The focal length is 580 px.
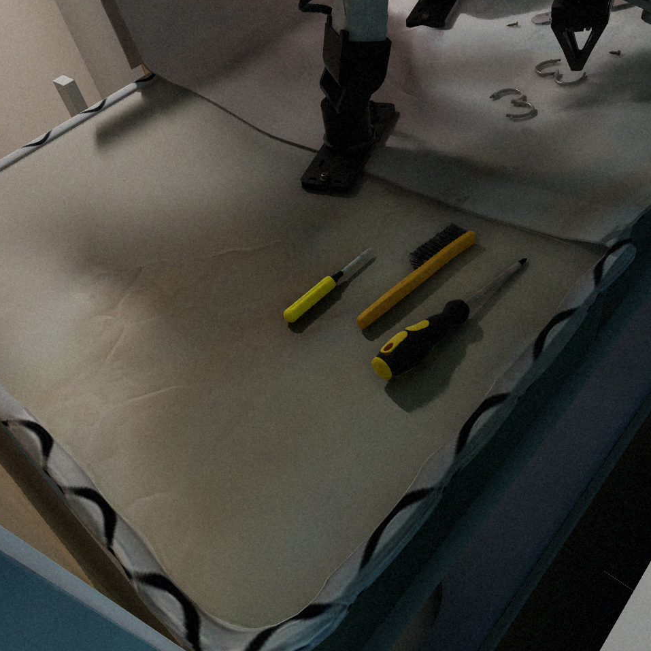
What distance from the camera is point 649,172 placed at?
24.94 inches

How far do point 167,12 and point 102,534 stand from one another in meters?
0.89

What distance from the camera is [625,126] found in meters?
0.72

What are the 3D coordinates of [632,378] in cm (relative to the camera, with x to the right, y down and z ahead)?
(92.4, 16.0, 176.5)

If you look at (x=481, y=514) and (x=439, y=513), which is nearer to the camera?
(x=439, y=513)

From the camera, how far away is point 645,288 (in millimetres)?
786

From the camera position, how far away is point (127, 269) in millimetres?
692

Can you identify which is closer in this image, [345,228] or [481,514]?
[481,514]

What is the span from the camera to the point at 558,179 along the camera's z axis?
67.6 centimetres

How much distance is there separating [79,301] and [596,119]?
67.4 centimetres

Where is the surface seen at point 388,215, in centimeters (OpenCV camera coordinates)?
(7.6, -13.3, 70.5)

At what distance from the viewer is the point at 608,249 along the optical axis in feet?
1.91

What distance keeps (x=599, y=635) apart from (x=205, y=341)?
5.928 ft

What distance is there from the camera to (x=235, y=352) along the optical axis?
0.58 m

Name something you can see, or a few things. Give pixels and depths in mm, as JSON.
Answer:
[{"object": "small yellow screwdriver", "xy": [292, 315], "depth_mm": 588}, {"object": "yellow brush", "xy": [445, 243], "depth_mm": 619}]

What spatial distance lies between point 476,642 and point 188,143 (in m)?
1.29

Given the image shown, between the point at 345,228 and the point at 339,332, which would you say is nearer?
the point at 339,332

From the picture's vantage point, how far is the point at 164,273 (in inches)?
26.76
